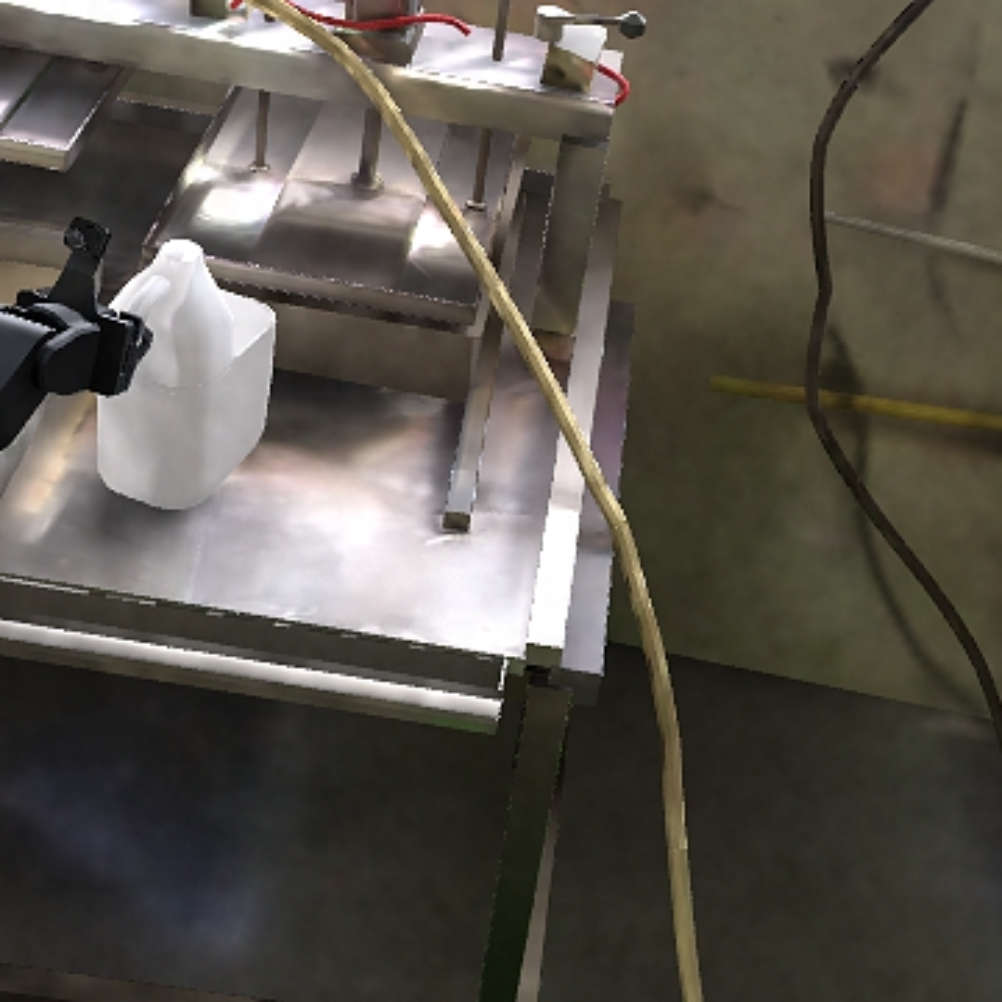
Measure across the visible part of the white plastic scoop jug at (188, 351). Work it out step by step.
Physical span ≈ 24.8 cm
Opposite edges: (170, 508), (201, 251)
Apparent span = √((201 − 170)² + (508 − 251)²) = 259 px
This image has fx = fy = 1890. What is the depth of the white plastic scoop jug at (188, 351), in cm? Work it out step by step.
Distance from the camera = focal length × physical span / apparent span = 1890 × 24.8 / 259 = 181.0 cm
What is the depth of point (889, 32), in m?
2.277
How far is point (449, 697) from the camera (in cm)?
166.7
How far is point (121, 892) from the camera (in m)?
2.420
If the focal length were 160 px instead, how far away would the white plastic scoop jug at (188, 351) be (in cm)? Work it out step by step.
Distance from the camera = focal length × physical span / apparent span = 160 × 24.8 / 259 = 15.3 cm
